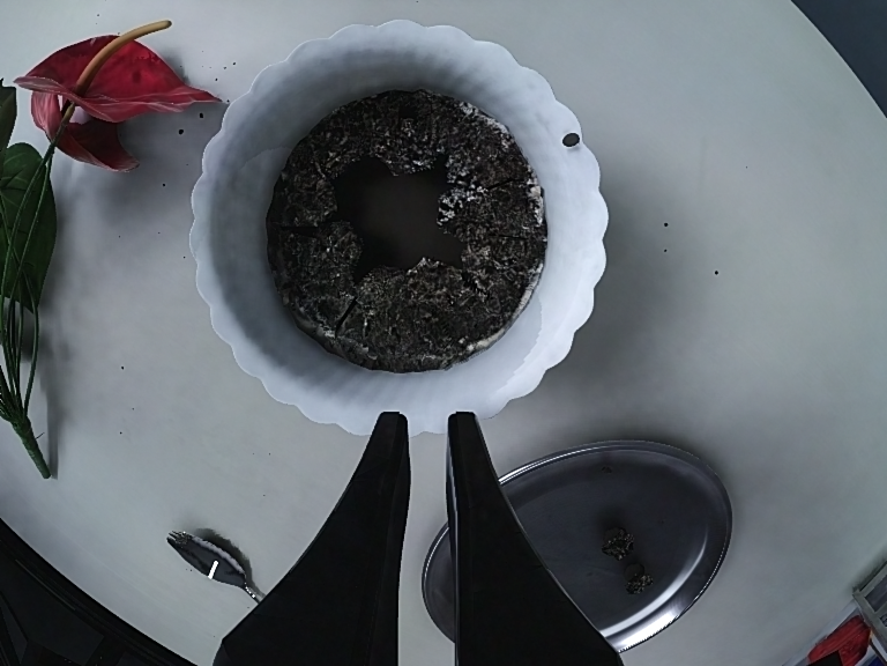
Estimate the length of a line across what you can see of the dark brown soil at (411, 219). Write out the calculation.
Actual span: about 9.9 cm
Edge pixels: (347, 360), (466, 103)
Span in pixels = sqrt((466 - 347)^2 + (360 - 103)^2) = 283 px
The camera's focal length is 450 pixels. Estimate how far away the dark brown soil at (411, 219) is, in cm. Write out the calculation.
Distance from the camera = focal length * actual span / span in pixels = 450 * 9.9 / 283 = 15.7 cm
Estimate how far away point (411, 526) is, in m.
0.25
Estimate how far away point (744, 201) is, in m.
0.20
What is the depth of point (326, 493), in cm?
24.5
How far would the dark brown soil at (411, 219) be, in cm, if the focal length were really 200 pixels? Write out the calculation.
Distance from the camera = focal length * actual span / span in pixels = 200 * 9.9 / 283 = 7.0 cm
